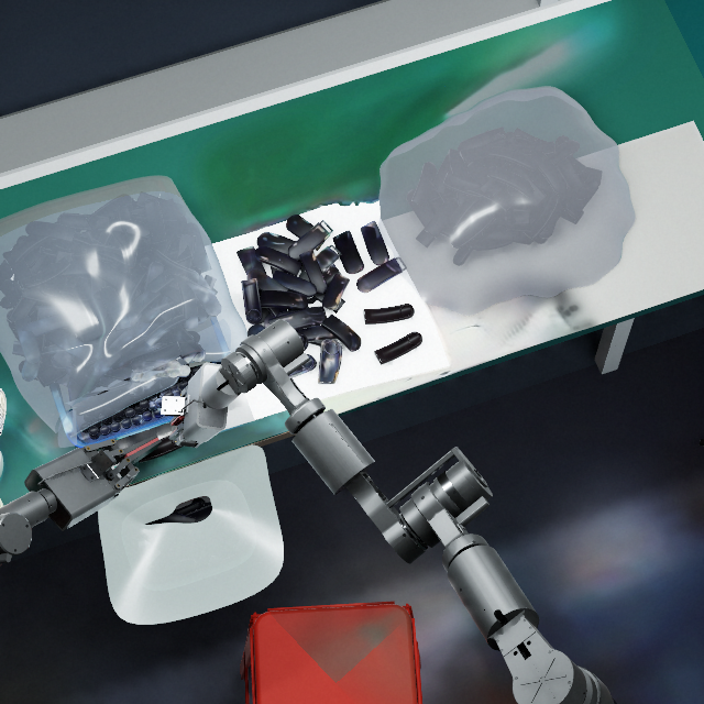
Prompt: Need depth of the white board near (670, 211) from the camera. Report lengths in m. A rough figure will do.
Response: 3.3 m

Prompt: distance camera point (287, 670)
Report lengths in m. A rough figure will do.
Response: 3.3 m

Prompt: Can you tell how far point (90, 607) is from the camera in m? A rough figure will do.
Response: 3.8 m

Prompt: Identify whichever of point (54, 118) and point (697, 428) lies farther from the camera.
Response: point (697, 428)

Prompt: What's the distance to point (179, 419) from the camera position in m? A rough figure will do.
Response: 3.1 m

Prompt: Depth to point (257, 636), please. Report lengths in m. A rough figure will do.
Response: 3.3 m

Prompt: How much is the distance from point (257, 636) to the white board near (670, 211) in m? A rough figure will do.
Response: 1.0 m

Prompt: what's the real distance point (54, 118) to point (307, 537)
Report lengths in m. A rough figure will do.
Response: 1.7 m

